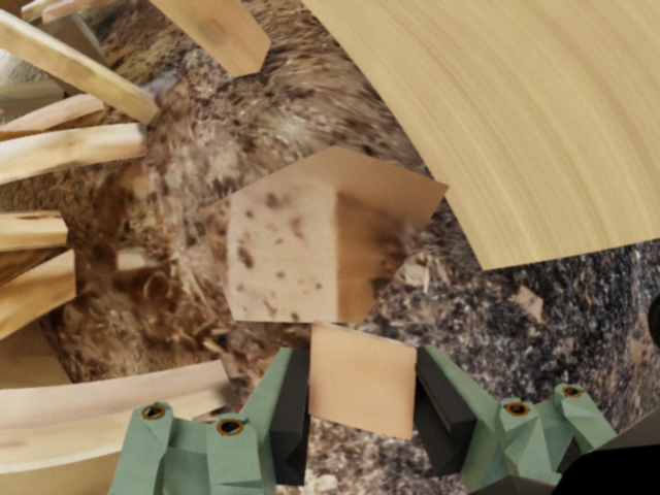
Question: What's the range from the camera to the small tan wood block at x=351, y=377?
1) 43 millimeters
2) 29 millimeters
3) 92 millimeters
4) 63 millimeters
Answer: 3)

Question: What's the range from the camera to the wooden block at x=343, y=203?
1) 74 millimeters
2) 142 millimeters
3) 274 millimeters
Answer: 3)

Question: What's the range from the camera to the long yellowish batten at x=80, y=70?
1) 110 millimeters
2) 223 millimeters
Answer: 2)

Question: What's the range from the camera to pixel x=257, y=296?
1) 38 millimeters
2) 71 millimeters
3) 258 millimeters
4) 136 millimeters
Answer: 3)

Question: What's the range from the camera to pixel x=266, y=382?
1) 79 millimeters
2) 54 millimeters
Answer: 1)

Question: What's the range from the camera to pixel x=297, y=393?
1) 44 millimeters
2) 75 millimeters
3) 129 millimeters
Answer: 2)

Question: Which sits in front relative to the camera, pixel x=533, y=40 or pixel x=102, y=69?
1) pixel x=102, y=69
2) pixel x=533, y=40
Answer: 2)

